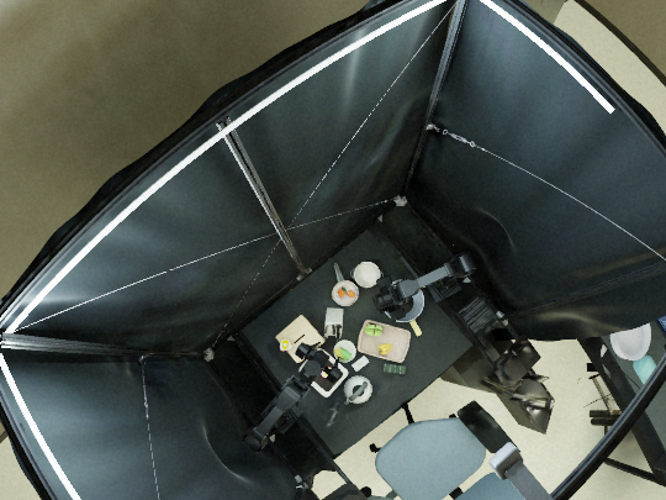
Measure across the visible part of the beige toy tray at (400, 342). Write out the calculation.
True size ≈ 23.1 cm
Edges: (359, 334), (408, 347)
Size in the image = √((408 - 359)² + (347 - 334)²) = 51 px
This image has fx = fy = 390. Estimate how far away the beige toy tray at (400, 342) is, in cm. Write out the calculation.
Depth = focal length × true size / size in the image = 390 × 23.1 / 51 = 176.6 cm
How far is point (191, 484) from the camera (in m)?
0.94
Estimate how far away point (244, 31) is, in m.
1.30
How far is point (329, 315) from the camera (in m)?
1.68
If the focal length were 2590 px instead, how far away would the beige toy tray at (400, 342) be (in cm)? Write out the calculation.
Depth = focal length × true size / size in the image = 2590 × 23.1 / 51 = 1173.1 cm
